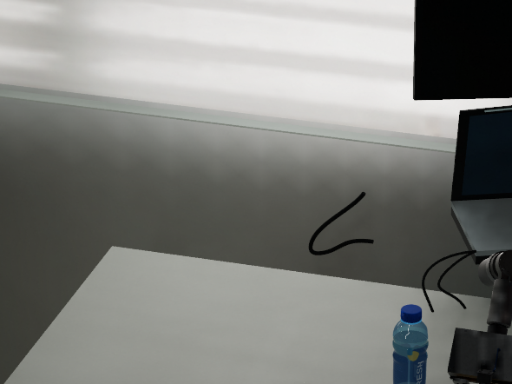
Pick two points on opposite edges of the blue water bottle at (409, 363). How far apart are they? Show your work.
Real size ≈ 6.6 cm
Edge pixels: (393, 363), (426, 364)
Apparent size = √((426 − 393)² + (364 − 363)²) = 33 px
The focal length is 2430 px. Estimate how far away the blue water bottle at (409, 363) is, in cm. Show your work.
Depth = focal length × real size / apparent size = 2430 × 6.6 / 33 = 486.0 cm
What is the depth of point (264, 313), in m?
5.126
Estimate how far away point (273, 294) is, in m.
5.200
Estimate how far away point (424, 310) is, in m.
5.131
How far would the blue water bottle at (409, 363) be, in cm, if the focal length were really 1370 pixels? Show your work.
Depth = focal length × real size / apparent size = 1370 × 6.6 / 33 = 274.0 cm
